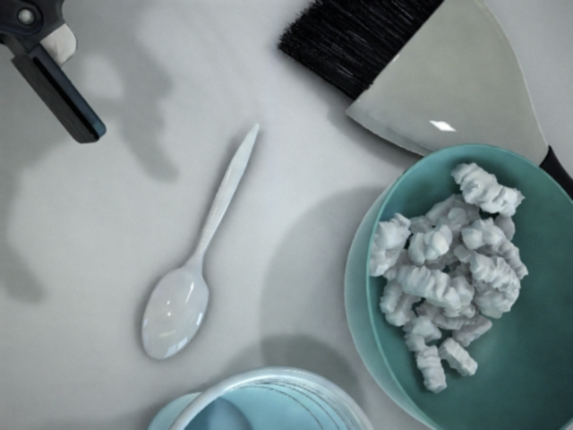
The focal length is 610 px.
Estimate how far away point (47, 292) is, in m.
0.32
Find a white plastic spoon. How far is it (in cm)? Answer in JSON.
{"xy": [168, 317], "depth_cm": 32.0}
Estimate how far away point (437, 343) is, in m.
0.39
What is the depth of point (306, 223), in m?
0.38
